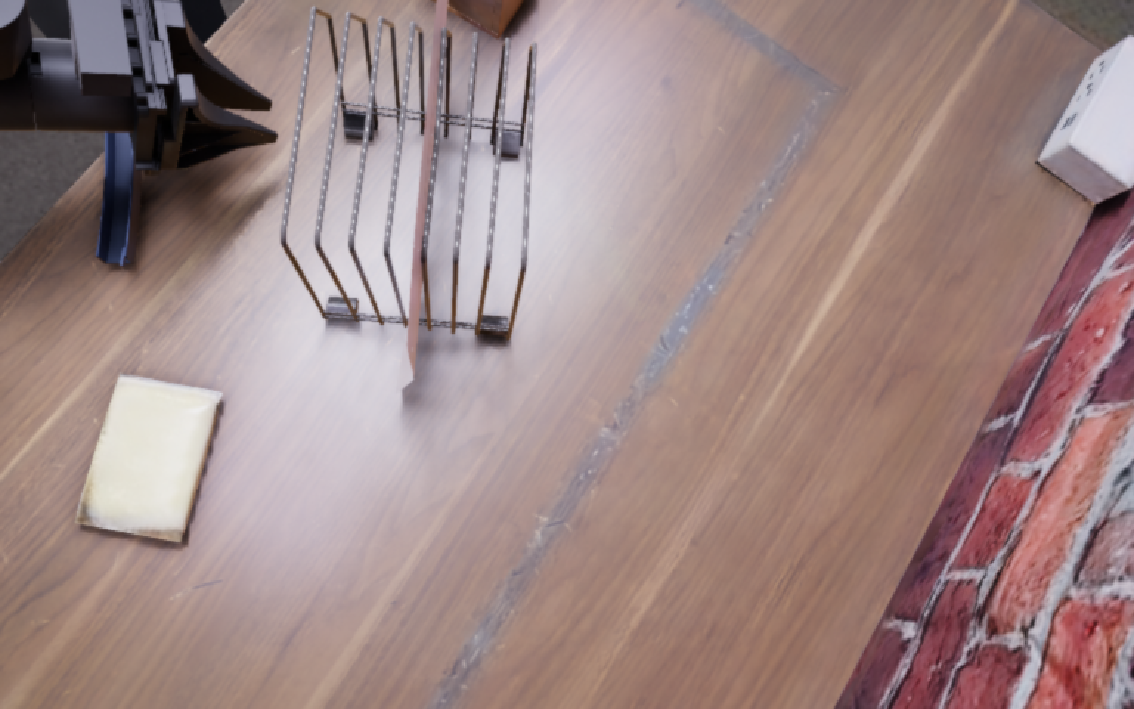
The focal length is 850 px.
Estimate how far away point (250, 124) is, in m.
0.618
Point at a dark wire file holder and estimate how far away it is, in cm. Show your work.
Location: (355, 118)
Edges: (340, 318), (366, 23)
Size in pixels = √((366 − 340)² + (318 − 23)²) = 296 px
Physical size ≈ 22.0 cm
Depth = focal length × physical size / size in pixels = 850 × 22.0 / 296 = 63.2 cm
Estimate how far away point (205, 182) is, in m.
0.694
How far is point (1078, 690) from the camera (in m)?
0.472
